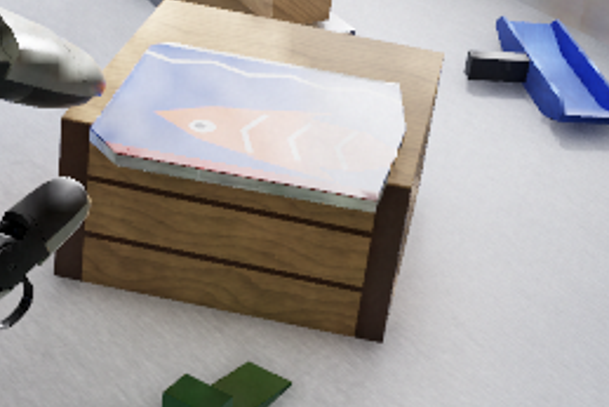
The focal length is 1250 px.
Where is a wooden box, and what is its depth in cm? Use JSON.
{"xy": [163, 107], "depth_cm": 53.4}
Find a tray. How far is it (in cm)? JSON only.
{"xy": [560, 88], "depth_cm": 82.7}
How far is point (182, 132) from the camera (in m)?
0.516
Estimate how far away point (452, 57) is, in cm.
85.9
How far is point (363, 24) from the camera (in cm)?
88.7
